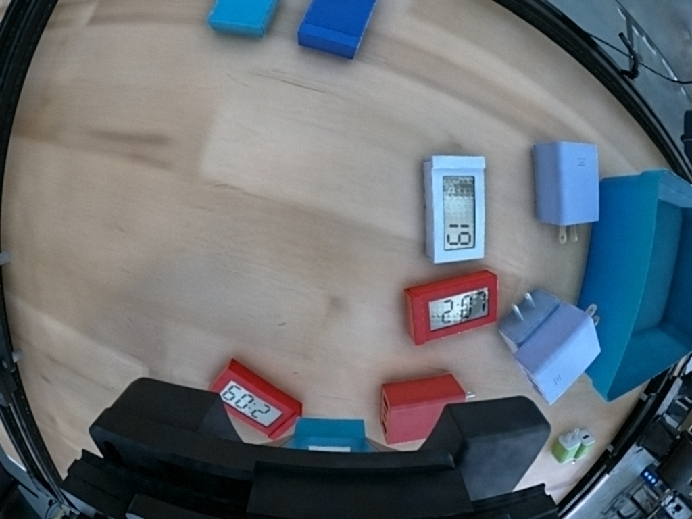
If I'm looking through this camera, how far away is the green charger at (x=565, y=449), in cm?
Approximately 23.5 centimeters
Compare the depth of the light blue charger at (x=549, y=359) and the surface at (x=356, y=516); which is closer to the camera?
The surface at (x=356, y=516)
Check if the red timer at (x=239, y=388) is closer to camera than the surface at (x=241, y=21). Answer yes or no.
No
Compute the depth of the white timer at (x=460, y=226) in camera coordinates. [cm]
Approximately 16.5 centimeters
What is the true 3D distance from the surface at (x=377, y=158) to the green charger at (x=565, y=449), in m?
Approximately 0.376 meters
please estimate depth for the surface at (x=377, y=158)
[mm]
Approximately 164 millimeters
